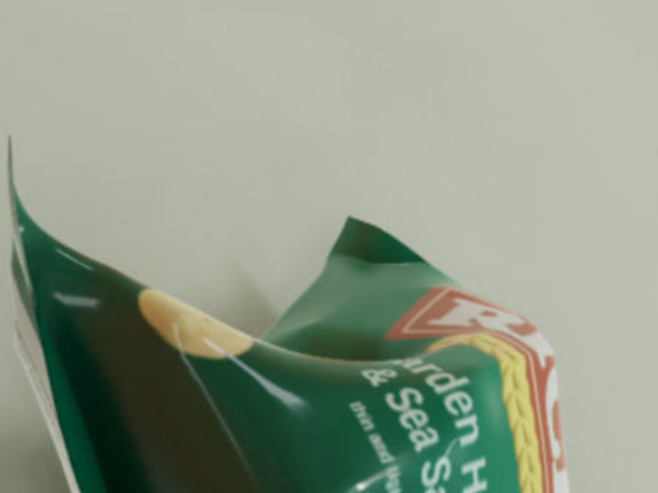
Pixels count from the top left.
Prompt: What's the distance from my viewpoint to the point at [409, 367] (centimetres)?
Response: The depth is 19.2cm.

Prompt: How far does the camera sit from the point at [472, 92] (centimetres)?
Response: That's 40.6cm.

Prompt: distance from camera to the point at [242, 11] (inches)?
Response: Its depth is about 14.9in.

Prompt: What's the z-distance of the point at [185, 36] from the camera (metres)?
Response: Approximately 0.355m.

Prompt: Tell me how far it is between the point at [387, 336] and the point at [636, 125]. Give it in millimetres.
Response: I get 245mm.

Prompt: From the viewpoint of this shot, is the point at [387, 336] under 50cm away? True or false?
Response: true

